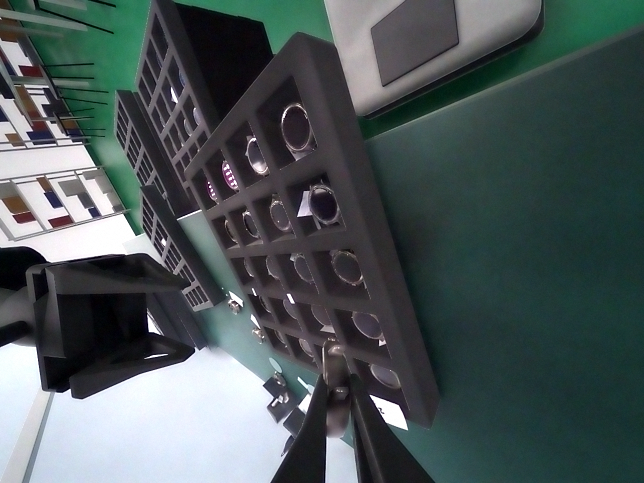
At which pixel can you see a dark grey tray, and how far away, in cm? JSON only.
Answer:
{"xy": [158, 216], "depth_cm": 58.8}

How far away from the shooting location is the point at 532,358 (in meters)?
0.171

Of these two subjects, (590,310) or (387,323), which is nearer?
(590,310)

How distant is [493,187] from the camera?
0.472ft

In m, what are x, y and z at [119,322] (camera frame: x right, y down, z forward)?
(-0.193, 0.078, 0.212)

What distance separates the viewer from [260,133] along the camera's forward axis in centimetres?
21.0

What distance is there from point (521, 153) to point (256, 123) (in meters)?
0.204

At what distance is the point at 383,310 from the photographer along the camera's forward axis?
20.2cm

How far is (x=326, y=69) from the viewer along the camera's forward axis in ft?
0.519

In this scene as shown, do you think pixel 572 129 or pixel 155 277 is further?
pixel 155 277

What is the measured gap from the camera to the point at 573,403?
165mm

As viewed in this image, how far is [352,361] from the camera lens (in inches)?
10.62

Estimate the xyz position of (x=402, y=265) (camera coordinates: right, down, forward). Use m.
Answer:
(0.077, 0.023, 0.211)

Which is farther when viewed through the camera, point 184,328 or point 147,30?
point 184,328

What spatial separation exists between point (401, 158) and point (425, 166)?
0.019 m

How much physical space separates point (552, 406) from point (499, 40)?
693 millimetres

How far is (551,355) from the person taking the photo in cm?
16.2

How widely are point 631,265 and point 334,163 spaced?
181 millimetres
